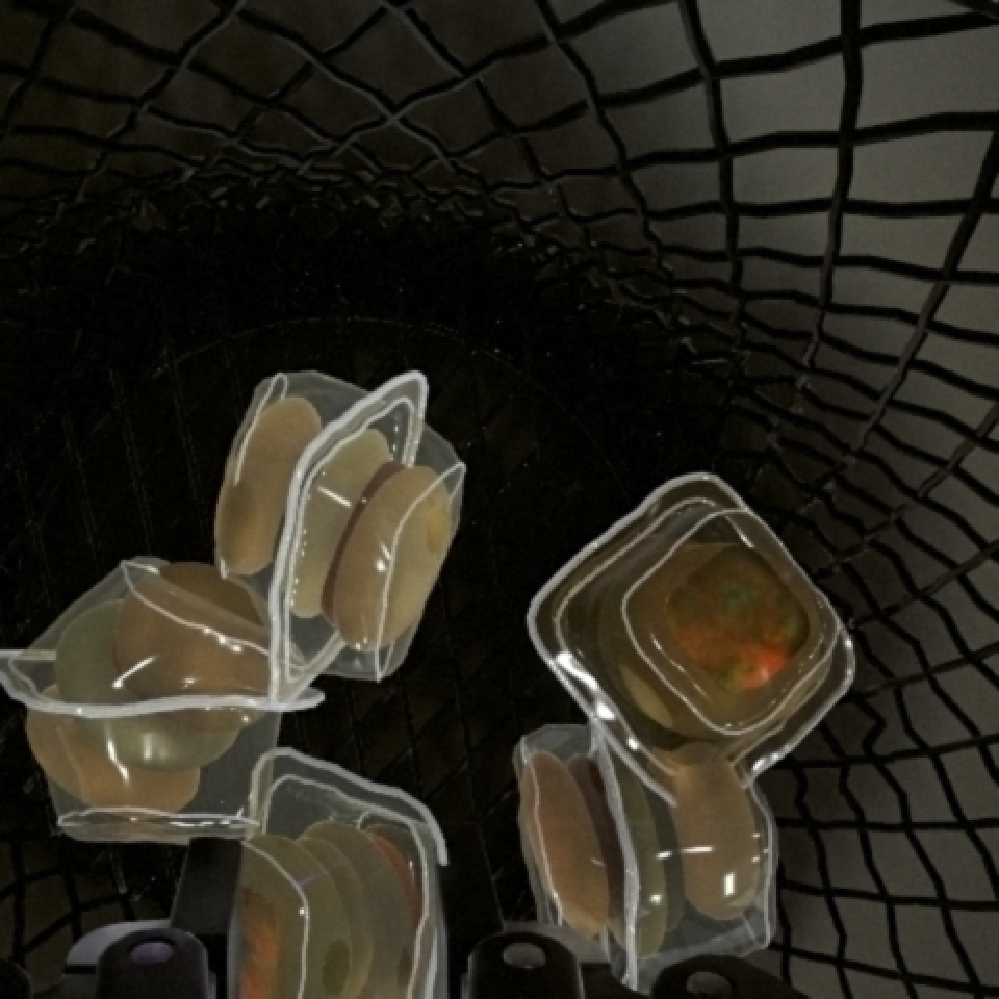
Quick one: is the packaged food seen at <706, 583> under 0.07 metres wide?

yep

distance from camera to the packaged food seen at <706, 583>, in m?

It's roughly 0.160 metres from the lens.

